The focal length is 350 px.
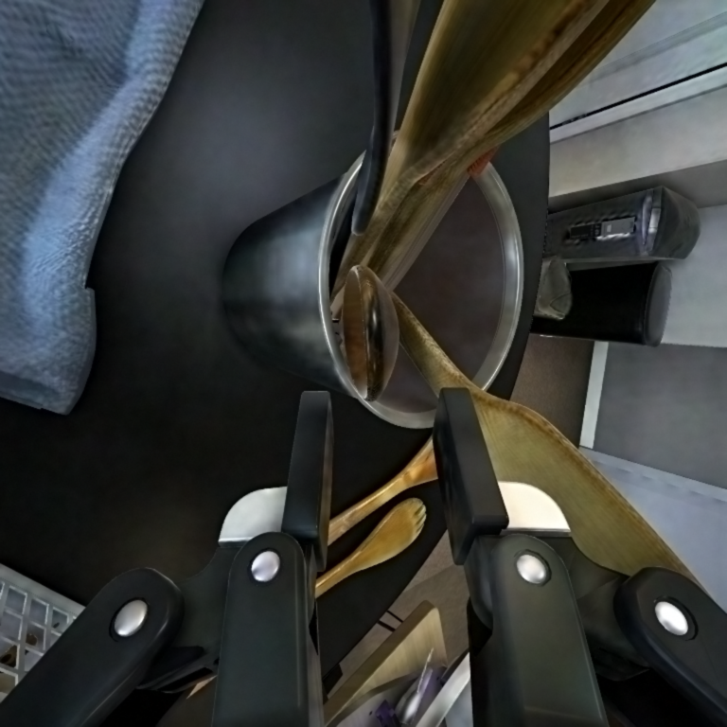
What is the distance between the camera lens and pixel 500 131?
0.122 metres

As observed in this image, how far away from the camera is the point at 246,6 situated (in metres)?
0.248

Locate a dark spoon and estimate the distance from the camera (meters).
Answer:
(366, 293), 0.087 meters

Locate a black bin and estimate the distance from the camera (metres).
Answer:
[642,300], 1.365 metres

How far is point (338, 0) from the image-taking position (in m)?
0.289

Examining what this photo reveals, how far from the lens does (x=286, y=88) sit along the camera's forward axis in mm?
273

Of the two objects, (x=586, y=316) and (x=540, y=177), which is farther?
(x=586, y=316)

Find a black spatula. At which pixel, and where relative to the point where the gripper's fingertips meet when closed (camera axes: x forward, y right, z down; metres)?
(386, 67), offset (-0.061, -0.004, -0.046)

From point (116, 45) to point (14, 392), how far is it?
198 mm

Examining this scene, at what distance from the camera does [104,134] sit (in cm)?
19.3

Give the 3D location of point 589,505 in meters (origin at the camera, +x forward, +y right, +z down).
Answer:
(0.118, 0.075, 0.047)

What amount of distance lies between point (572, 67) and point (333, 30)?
28.3 cm

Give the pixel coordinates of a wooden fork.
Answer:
(390,530)

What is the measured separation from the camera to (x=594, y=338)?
1.576m

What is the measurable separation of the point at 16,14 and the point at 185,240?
0.118 metres

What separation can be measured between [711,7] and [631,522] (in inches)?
70.85

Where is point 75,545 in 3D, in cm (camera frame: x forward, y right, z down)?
(22.9, -18.7, 11.8)

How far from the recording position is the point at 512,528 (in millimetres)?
66

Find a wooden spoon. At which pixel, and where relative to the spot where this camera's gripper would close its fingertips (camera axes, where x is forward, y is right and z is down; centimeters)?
(425, 471), offset (32.0, 6.7, 11.5)

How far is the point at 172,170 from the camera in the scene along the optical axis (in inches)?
9.23

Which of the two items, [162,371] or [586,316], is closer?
[162,371]

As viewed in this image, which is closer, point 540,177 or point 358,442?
point 358,442
